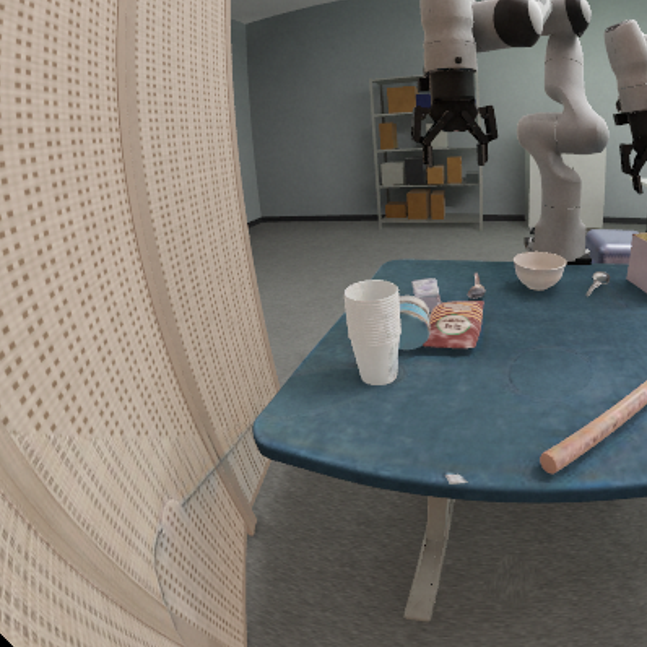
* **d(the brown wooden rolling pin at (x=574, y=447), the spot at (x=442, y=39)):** 23 in
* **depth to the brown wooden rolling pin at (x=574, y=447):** 13 in
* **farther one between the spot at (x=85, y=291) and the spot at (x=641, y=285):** the spot at (x=641, y=285)
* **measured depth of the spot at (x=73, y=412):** 17 in
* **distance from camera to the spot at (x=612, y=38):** 14 in
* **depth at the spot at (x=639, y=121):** 16 in
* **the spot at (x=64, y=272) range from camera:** 17 in
